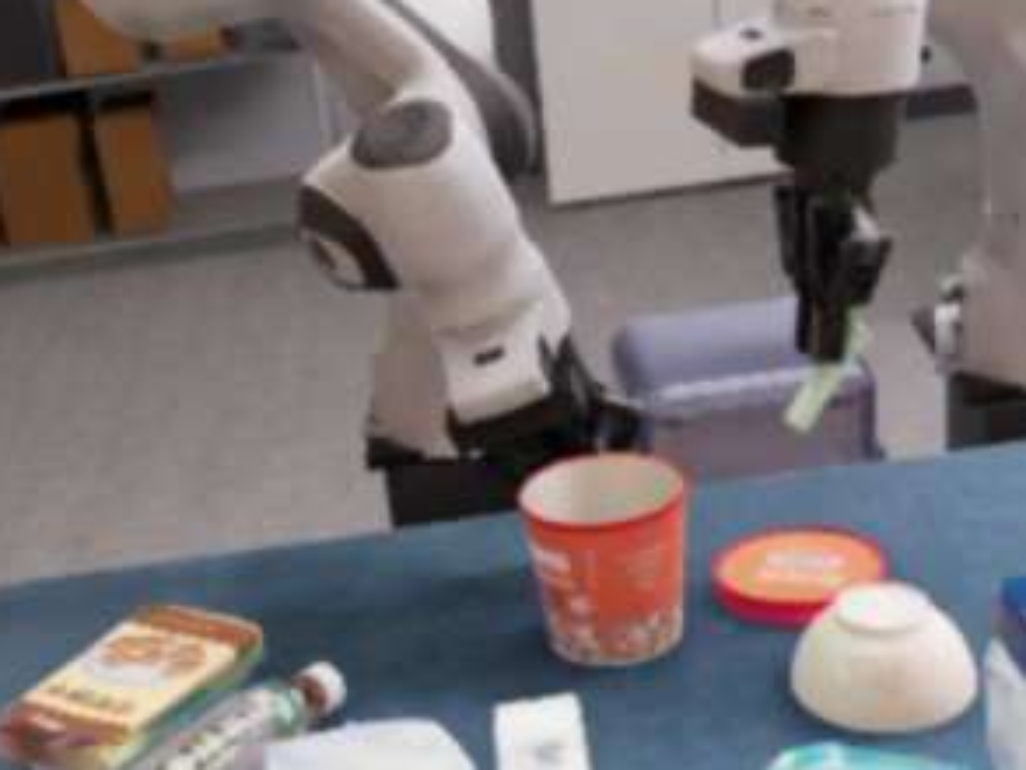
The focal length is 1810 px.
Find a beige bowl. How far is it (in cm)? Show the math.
Position in the image: (912, 652)
Opposite edges: (794, 658), (969, 658)
Size in pixels = 969 - 794 = 175 px
Physical size ≈ 10.4 cm
Depth = focal length * physical size / size in pixels = 1810 * 10.4 / 175 = 107.6 cm
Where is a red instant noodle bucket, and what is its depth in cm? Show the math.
Position in the image: (604, 579)
Opposite edges: (602, 455), (602, 665)
Size in pixels = 665 - 455 = 210 px
Physical size ≈ 14.6 cm
Depth = focal length * physical size / size in pixels = 1810 * 14.6 / 210 = 125.8 cm
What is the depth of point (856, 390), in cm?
153.6
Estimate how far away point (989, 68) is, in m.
1.396
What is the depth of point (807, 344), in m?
1.168
